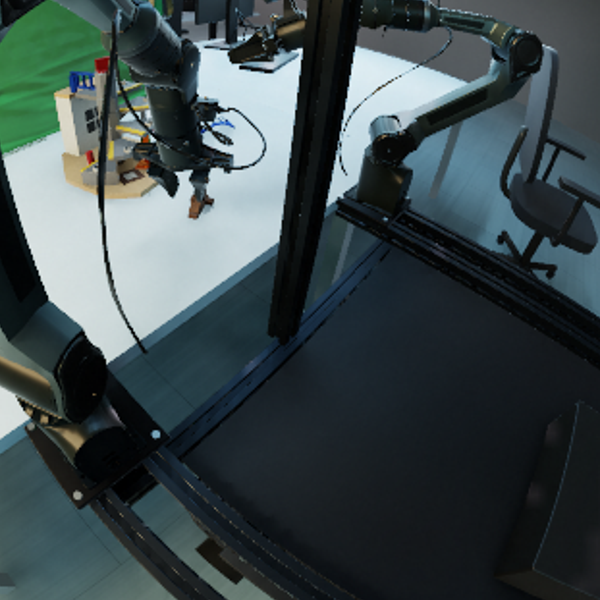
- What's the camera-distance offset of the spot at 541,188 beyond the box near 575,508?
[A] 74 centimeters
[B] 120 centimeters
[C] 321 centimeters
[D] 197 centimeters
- B
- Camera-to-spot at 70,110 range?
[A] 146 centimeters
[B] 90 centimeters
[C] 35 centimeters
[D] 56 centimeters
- D
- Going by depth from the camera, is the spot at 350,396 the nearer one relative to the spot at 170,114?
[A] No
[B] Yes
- A
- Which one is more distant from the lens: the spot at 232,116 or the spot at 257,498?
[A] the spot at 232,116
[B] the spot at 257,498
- A
